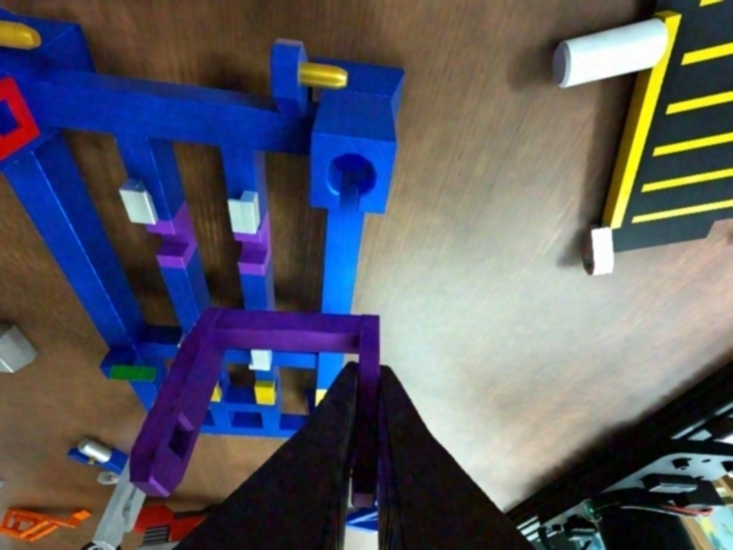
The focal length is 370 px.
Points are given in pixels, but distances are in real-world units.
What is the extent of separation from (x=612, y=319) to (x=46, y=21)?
0.263 meters

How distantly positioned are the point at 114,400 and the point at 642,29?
0.341 metres

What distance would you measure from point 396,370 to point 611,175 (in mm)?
156

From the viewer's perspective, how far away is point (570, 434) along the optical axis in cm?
30.5

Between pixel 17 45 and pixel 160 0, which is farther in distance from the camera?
pixel 160 0

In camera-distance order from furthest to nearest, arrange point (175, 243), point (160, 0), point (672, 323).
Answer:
point (672, 323)
point (175, 243)
point (160, 0)

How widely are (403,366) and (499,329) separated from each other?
0.063 m

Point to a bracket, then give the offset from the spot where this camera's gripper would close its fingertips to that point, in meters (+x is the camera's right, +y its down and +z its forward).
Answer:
(153, 452), offset (-0.043, 0.007, -0.027)

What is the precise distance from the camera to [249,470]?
0.362m

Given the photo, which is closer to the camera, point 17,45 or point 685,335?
point 17,45

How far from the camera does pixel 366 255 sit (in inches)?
6.76

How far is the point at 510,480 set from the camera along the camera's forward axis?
0.380 m

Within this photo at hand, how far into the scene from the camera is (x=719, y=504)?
0.911ft

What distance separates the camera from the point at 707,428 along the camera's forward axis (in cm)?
24.1

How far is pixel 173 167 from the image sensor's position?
12.4 centimetres

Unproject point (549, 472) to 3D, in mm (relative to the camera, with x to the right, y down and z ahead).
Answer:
(178, 192, 363)

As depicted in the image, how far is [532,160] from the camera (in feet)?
0.457

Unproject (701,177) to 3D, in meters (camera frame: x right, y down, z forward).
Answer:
(0.124, -0.036, 0.139)
